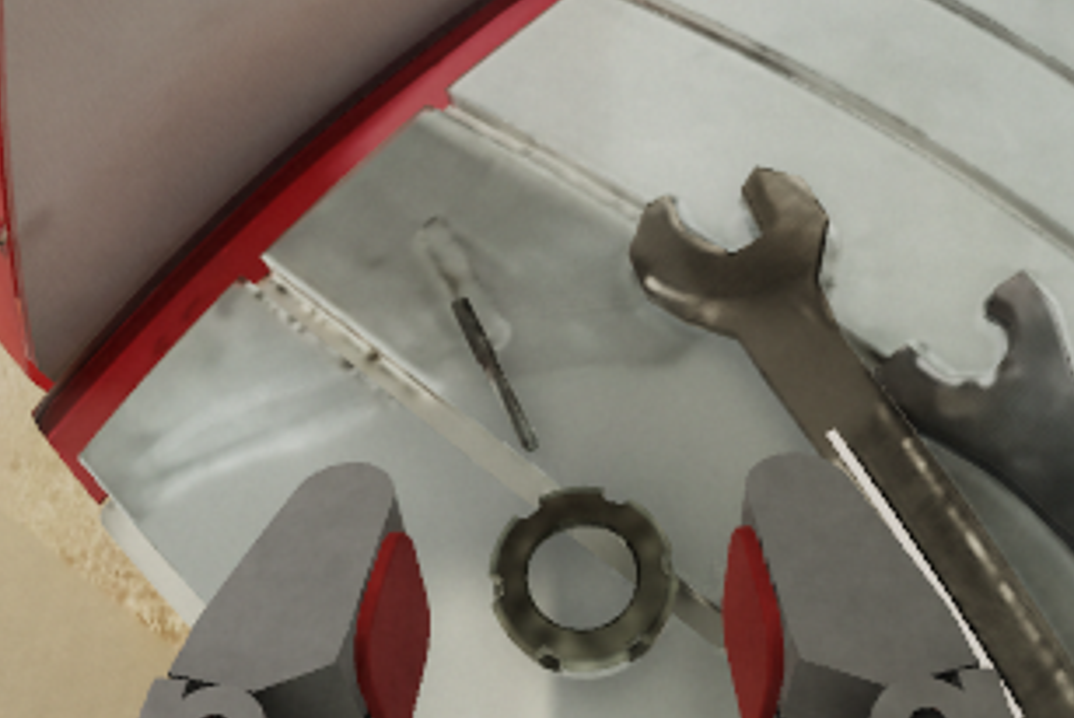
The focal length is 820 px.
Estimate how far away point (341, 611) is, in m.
0.118
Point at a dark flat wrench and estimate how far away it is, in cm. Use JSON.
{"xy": [1019, 422], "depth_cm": 21.1}
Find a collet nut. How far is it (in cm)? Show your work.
Location: (613, 639)
Edge pixels: (518, 647), (650, 514)
Size in the image = √((650 - 518)² + (647 - 514)²) = 187 px
True size ≈ 4.3 cm
Depth = focal length × true size / size in the image = 820 × 4.3 / 187 = 18.9 cm
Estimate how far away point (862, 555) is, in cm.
12.3
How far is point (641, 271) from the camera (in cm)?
22.8
